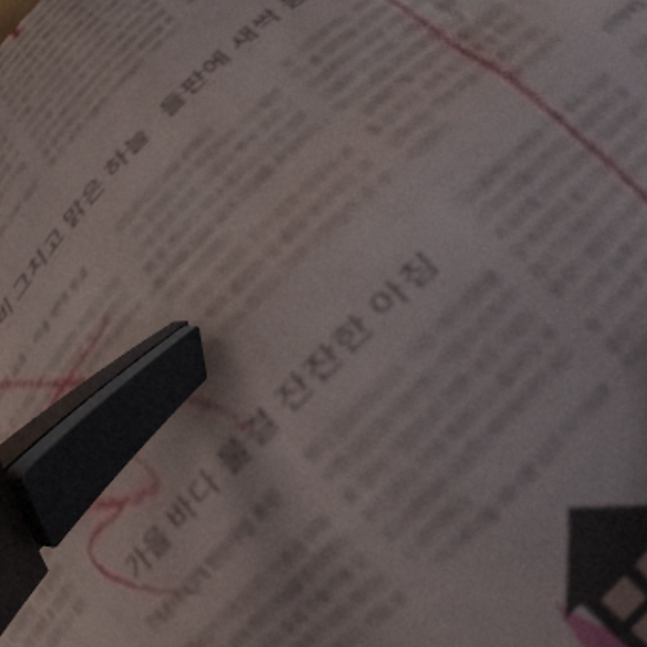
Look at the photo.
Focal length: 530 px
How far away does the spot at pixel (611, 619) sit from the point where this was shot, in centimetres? 8.4 cm
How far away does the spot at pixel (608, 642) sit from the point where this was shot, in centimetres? 8.3 cm
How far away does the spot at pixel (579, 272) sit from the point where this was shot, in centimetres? 9.9 cm
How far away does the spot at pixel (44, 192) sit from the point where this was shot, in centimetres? 13.7 cm
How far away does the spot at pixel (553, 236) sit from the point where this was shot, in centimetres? 10.1 cm
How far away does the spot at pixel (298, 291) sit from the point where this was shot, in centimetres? 11.0 cm
